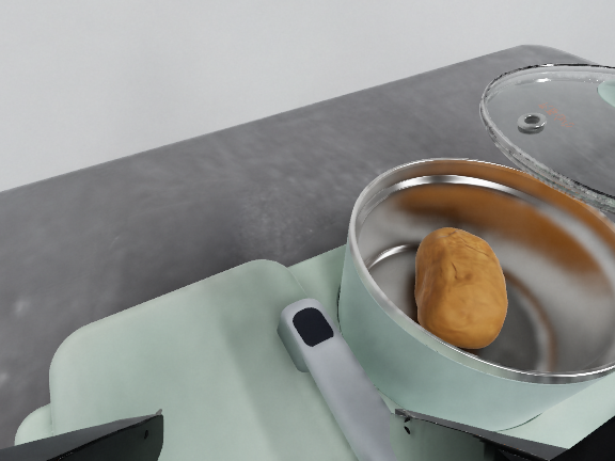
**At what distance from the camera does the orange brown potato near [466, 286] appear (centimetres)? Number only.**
24.4

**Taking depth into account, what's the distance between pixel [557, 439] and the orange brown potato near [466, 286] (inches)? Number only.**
4.0

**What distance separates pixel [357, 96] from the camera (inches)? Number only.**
25.0

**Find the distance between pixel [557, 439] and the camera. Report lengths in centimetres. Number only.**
23.8

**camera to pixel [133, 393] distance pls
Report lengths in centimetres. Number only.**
20.4

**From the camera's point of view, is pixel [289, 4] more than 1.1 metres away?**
no

